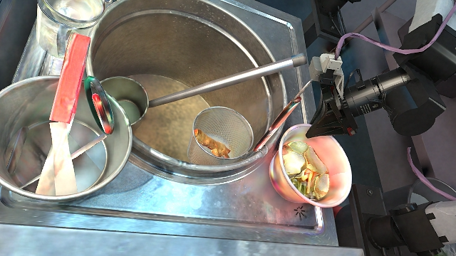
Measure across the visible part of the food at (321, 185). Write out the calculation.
Actual size ≈ 4.7 cm
Edge pixels: (321, 174), (321, 198)
Apparent size = 198 - 174 = 24 px
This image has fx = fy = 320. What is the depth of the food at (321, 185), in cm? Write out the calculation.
Depth = focal length * actual size / apparent size = 320 * 4.7 / 24 = 62.7 cm
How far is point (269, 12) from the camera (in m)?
0.878
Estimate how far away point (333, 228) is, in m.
0.646
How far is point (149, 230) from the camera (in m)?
0.490
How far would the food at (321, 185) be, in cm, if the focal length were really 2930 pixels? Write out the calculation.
Depth = focal length * actual size / apparent size = 2930 * 4.7 / 24 = 573.8 cm
